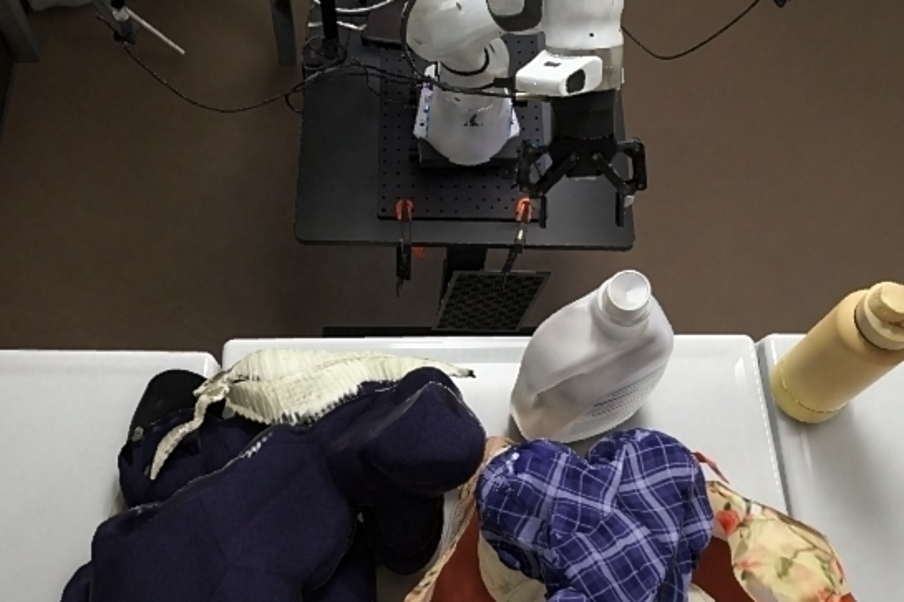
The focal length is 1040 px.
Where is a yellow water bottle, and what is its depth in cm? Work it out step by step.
Pixel: (803, 373)
Endpoints: (809, 332), (863, 391)
Apparent span = sqrt((863 - 809)^2 + (391 - 332)^2) = 80 px
True span ≈ 8.8 cm
Depth = focal length * true span / apparent span = 1040 * 8.8 / 80 = 114.4 cm
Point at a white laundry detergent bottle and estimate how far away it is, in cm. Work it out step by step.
Pixel: (602, 380)
Endpoints: (512, 414), (666, 319)
Apparent span = sqrt((666 - 512)^2 + (414 - 319)^2) = 181 px
True span ≈ 21.0 cm
Depth = focal length * true span / apparent span = 1040 * 21.0 / 181 = 120.7 cm
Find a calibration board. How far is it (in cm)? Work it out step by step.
Pixel: (473, 304)
Endpoints: (442, 299), (535, 302)
Apparent span = sqrt((535 - 442)^2 + (302 - 299)^2) = 93 px
True span ≈ 19.3 cm
Depth = focal length * true span / apparent span = 1040 * 19.3 / 93 = 215.8 cm
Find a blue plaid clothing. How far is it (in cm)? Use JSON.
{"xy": [644, 538], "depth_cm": 100.9}
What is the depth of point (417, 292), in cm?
262.6
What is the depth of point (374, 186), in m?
1.86
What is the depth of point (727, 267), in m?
2.70
